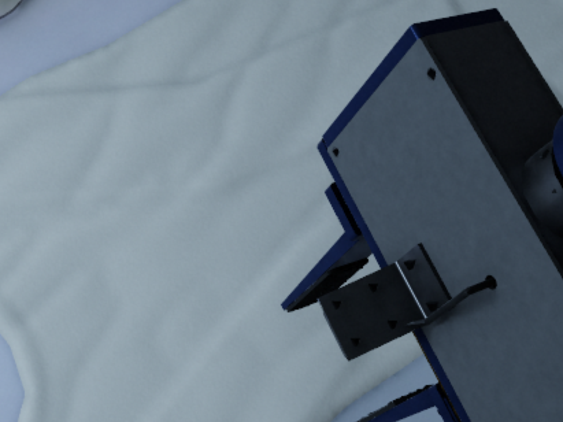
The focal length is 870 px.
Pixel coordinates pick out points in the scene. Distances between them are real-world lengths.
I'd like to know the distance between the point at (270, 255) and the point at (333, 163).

About 0.320 m.

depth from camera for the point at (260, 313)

About 0.666 m.

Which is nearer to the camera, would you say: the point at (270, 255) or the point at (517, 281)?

The point at (517, 281).

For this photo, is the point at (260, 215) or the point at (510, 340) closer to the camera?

The point at (510, 340).

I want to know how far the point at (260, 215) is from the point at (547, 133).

About 0.397 m.

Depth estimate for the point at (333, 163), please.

About 0.368 m.

